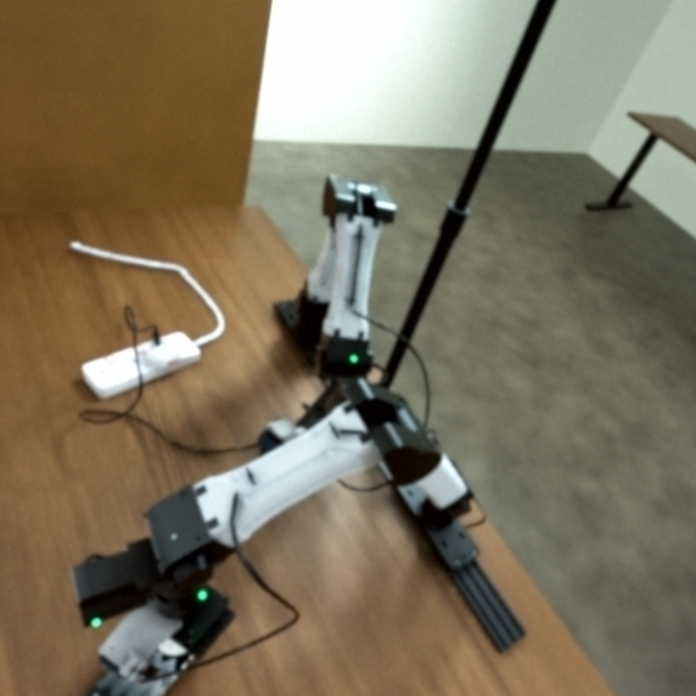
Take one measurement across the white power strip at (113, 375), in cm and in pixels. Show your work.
Actual size ≈ 6.6 cm
Endpoints: (107, 357), (119, 391)
Size in pixels = √((119 - 107)² + (391 - 357)²) = 36 px
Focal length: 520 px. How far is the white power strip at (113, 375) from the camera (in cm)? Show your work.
Distance from the camera = focal length · actual size / size in pixels = 520 · 6.6 / 36 = 95.3 cm
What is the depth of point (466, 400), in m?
2.32
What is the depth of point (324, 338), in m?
0.82
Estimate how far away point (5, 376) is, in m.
0.88
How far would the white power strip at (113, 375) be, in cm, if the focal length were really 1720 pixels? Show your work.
Distance from the camera = focal length · actual size / size in pixels = 1720 · 6.6 / 36 = 315.3 cm
